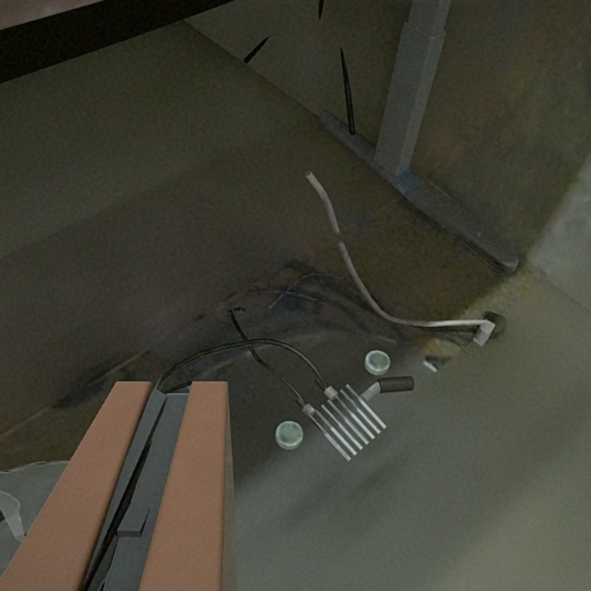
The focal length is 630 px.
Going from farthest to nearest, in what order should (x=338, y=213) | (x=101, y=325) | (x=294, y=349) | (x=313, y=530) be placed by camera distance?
(x=338, y=213) > (x=101, y=325) > (x=313, y=530) > (x=294, y=349)

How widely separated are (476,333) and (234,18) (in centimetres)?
115.4

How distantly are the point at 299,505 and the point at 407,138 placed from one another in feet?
2.803

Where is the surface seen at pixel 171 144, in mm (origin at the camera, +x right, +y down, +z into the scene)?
(-314, -382, 1590)

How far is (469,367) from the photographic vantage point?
1.227m

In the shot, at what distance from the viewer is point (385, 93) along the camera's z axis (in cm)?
149.3

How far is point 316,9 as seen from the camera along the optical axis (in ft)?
5.039

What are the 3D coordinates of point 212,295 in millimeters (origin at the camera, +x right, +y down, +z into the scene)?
(-170, 1, 1290)

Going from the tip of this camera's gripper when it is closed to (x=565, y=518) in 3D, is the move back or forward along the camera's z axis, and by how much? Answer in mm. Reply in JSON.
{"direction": "forward", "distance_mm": 968}

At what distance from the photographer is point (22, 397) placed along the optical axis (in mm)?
1109

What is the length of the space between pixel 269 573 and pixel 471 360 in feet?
1.847

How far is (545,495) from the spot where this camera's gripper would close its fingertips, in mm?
1131

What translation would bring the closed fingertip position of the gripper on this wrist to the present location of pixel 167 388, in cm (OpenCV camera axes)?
(-21.8, 14.6, 106.4)

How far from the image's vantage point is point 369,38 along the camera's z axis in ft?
4.758

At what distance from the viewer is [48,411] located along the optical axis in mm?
1097

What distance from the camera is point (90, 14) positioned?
1.106 meters

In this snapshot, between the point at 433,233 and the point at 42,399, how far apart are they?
907 millimetres

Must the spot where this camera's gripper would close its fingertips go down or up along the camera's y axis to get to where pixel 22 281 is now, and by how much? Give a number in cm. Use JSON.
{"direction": "up", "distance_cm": 5.2}

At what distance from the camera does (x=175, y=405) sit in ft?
0.236

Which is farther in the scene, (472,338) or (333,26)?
(333,26)

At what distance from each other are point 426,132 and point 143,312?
759 millimetres

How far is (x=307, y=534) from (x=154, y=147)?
1.019m

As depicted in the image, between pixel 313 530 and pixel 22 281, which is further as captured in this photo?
pixel 22 281

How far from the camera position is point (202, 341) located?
121.7cm

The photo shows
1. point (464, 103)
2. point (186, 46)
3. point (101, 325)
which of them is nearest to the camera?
point (101, 325)

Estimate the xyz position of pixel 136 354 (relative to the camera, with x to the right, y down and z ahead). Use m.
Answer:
(-0.301, 0.111, 1.186)

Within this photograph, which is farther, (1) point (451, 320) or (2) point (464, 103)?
(2) point (464, 103)
